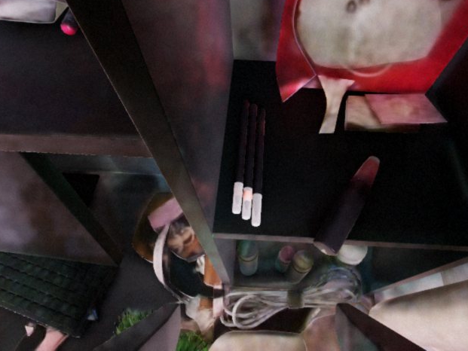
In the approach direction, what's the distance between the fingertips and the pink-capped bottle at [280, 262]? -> Approx. 396 mm.
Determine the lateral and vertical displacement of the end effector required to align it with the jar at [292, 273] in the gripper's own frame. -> The sideways and vertical offset from the gripper's axis to the jar at [292, 273] is 61 mm right and 156 mm down.
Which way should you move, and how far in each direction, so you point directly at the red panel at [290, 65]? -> That's 34 mm right and 136 mm up.
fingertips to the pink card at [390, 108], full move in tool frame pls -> It's 149 mm right, 99 mm up and 234 mm forward.
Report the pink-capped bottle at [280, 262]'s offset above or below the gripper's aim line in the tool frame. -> For the arm to point straight at the pink-capped bottle at [280, 262], its up/down shift in the tool frame is 148 mm down.
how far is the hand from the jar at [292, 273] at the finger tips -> That's about 409 mm.
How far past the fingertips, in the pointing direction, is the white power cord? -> Around 375 mm forward.
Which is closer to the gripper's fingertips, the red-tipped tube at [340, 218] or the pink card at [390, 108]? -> The red-tipped tube sits closer.
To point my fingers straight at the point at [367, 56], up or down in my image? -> Up.
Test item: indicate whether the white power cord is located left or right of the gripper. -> Right.
